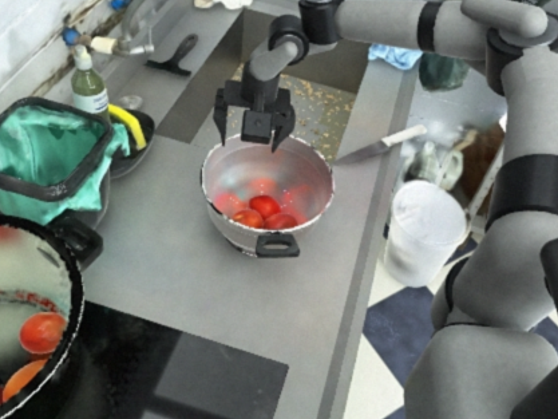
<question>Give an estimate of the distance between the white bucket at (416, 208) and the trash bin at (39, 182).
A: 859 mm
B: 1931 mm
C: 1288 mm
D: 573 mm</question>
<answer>C: 1288 mm</answer>
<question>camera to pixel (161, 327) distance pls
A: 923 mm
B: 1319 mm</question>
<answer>A: 923 mm</answer>
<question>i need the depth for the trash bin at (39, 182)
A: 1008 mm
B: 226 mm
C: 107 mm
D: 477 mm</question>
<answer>A: 1008 mm</answer>
